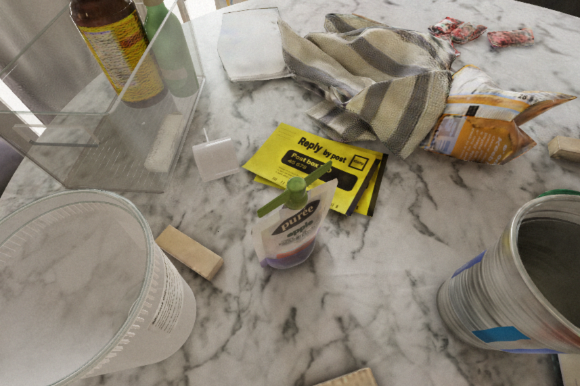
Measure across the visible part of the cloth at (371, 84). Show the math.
Real size ≈ 24.5 cm
Edge pixels: (284, 61), (445, 105)
Size in the image = √((445 - 284)² + (105 - 61)²) = 167 px
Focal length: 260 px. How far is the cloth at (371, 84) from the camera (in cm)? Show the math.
Distance = focal length · real size / size in the image = 260 · 24.5 / 167 = 38.1 cm
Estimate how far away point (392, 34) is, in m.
0.364
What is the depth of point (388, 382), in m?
0.225
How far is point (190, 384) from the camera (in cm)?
23.2
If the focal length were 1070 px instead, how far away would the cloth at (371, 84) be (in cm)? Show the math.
Distance = focal length · real size / size in the image = 1070 · 24.5 / 167 = 157.0 cm
